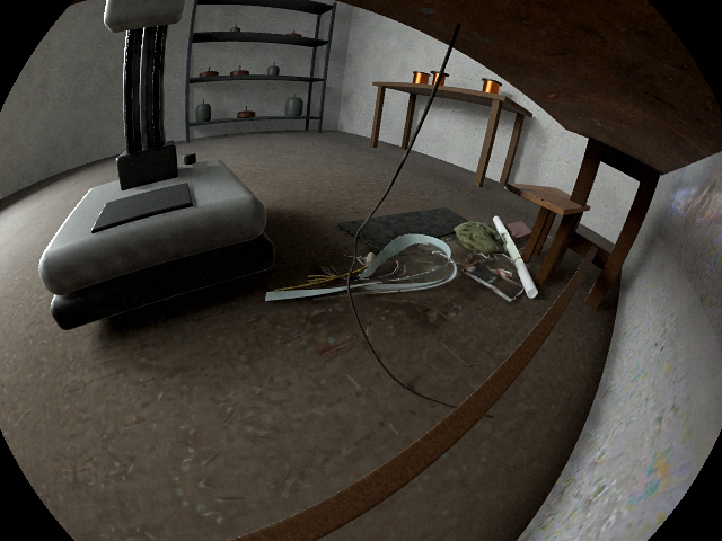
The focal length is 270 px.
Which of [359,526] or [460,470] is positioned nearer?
[359,526]

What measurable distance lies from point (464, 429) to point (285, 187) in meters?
1.118

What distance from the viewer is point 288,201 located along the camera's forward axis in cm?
96.9

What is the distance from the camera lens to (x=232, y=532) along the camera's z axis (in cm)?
17.9

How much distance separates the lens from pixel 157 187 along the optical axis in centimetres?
47.4

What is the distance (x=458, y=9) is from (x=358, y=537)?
52.1 centimetres

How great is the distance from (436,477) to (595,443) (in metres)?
0.246

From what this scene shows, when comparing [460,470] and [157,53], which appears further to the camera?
[157,53]

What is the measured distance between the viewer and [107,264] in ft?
1.004

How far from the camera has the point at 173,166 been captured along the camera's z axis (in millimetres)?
514

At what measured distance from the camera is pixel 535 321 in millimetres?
554

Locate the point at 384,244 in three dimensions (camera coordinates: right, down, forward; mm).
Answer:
(64, -74, 753)

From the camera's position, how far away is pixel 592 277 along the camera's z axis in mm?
801

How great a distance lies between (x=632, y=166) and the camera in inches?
17.11

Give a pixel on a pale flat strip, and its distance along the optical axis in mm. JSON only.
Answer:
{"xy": [394, 249], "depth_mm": 702}

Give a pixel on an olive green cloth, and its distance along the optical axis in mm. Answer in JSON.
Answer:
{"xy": [466, 233], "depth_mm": 855}

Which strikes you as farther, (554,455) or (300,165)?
(300,165)

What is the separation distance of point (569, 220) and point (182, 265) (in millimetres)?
906

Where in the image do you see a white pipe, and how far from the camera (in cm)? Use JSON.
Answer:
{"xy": [509, 244], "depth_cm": 84.3}

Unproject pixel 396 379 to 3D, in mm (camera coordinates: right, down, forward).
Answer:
(54, 166, 389)
